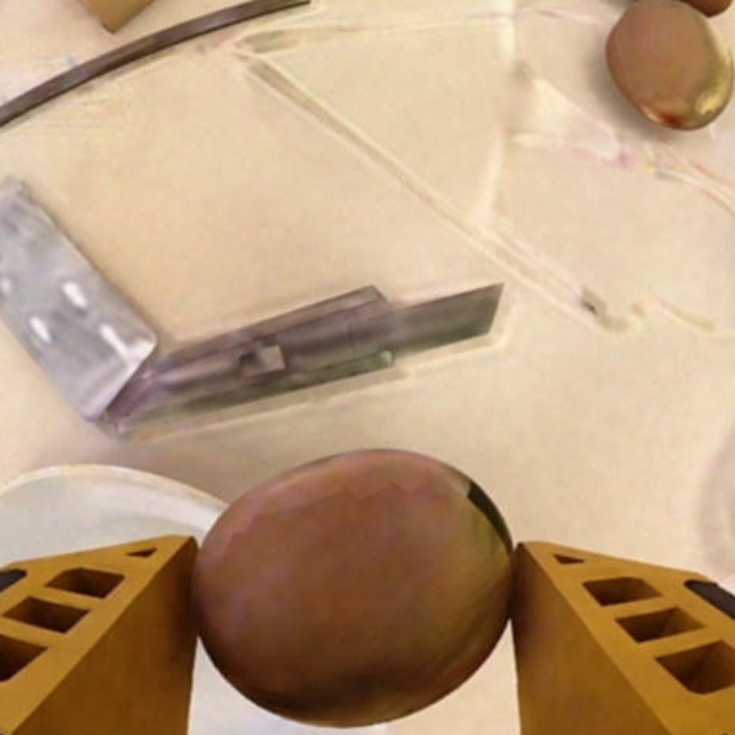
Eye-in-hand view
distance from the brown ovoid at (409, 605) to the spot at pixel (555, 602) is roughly 22 mm
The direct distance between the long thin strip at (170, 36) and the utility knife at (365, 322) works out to 151 mm.
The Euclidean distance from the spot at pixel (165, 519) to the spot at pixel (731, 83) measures 284 mm.
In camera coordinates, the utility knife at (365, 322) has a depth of 182 mm.
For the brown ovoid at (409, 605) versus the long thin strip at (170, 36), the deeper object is the long thin strip.
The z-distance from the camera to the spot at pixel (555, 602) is 67 mm.
